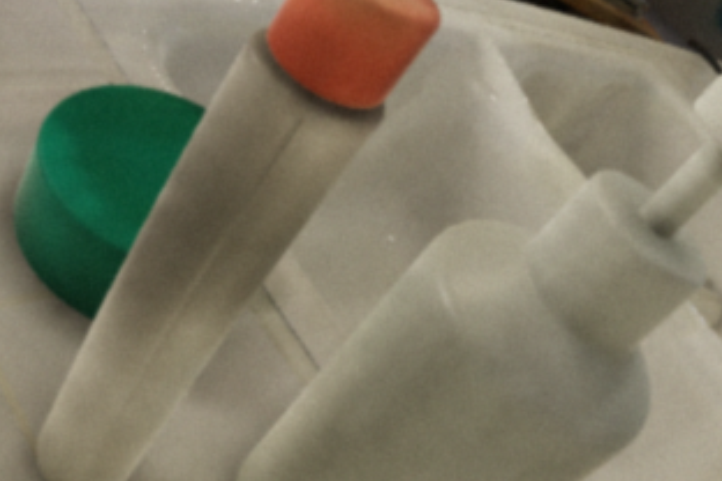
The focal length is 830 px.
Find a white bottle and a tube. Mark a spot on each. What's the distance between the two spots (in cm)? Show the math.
White bottle: pixel (524, 375), depth ~ 18.3 cm
Tube: pixel (352, 47), depth ~ 13.5 cm
Difference in the image plane ~ 6.9 cm
Depth difference = 18.3 - 13.5 = 4.8 cm
Distance = sqrt(difference in the image plane**2 + depth difference**2) = sqrt(6.9**2 + 4.8**2) = 8.4 cm
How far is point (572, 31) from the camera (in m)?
0.902
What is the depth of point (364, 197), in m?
0.735
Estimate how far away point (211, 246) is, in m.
0.163
